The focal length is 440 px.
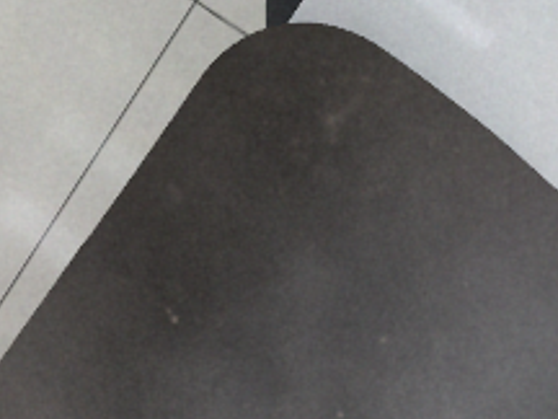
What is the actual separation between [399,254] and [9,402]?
0.316ft

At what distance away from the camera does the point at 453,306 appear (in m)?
0.099

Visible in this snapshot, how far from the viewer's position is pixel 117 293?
3.78 inches

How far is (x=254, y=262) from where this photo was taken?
9.8 cm

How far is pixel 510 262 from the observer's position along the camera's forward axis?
101 millimetres

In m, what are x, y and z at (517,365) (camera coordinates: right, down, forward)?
(0.055, 0.037, 0.098)

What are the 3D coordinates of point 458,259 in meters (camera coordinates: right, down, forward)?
(0.040, 0.013, 0.100)

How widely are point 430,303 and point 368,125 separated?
4.2 centimetres

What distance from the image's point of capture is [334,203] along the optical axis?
101 mm

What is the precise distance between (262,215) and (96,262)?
0.039 meters

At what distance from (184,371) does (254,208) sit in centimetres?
4.0

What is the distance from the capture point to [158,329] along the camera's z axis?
0.095 meters

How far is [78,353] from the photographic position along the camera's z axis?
0.094 metres

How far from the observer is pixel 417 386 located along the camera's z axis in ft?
0.315

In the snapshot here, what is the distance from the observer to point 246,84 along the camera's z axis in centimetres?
10.4

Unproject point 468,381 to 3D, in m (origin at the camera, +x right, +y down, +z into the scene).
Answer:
(0.043, 0.040, 0.097)
